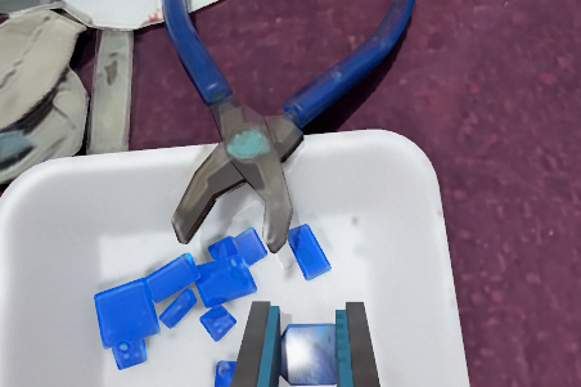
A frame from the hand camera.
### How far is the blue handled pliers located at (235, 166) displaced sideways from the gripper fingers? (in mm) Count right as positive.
-25

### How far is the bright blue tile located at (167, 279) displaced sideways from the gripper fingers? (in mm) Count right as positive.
-53

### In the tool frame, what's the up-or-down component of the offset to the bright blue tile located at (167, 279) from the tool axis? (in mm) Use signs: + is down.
-5

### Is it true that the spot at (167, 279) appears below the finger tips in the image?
no

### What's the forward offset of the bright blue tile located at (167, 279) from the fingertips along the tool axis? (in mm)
19

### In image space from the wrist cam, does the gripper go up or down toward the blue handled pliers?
up

